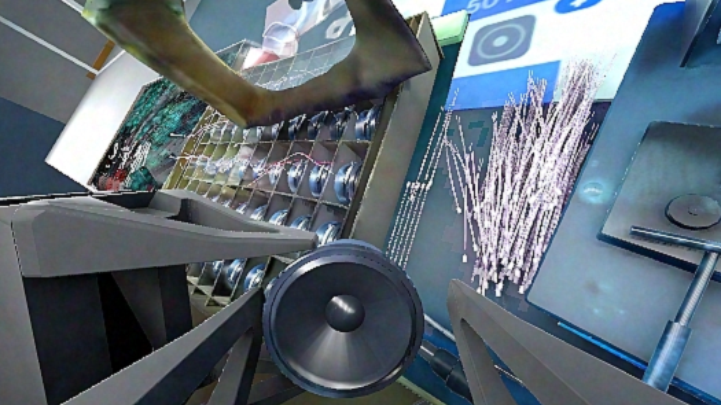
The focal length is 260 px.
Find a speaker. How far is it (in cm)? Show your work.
Position in the image: (365, 324)
Opposite edges: (272, 357), (414, 285)
Apparent size = √((414 - 272)² + (357 - 285)²) = 159 px
True size ≈ 5.9 cm
Depth = focal length × true size / apparent size = 260 × 5.9 / 159 = 9.6 cm
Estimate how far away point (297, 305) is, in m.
0.10
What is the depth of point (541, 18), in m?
0.28
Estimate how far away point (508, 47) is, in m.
0.29
